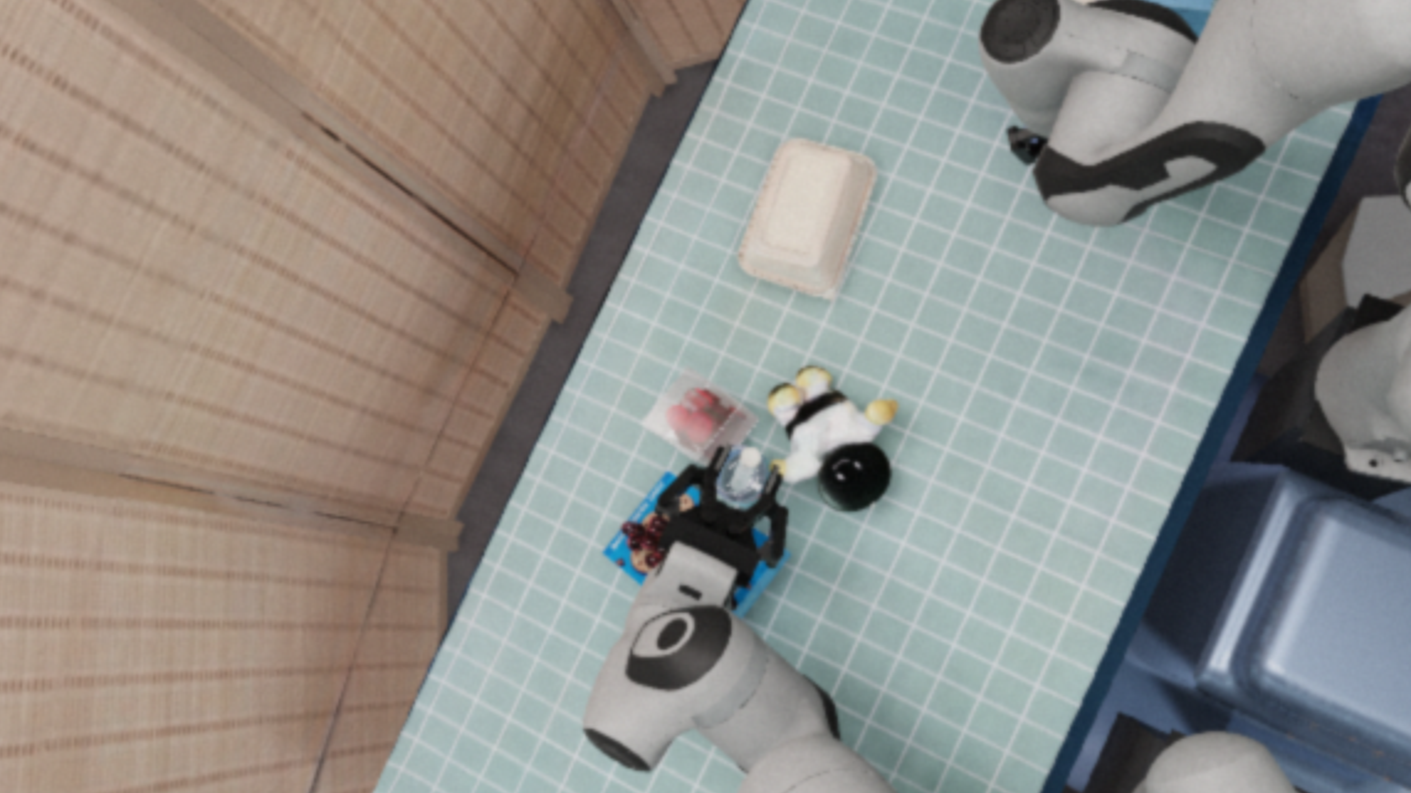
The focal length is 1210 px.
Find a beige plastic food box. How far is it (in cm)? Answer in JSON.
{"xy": [816, 176], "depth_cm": 140.1}
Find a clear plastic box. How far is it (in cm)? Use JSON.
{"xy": [700, 401], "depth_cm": 134.4}
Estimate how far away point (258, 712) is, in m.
1.683
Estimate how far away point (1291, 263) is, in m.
1.304
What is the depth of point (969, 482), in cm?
135.4
